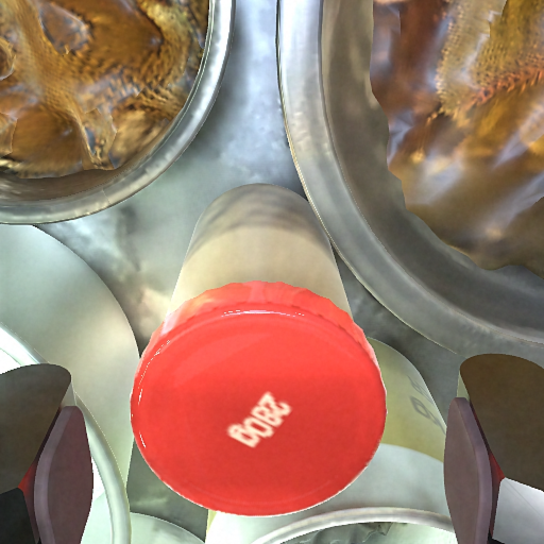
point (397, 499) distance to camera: 17.9 cm.
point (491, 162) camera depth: 24.4 cm.
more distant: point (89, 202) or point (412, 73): Point (412, 73).
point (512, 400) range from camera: 13.1 cm.
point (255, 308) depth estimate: 14.0 cm.
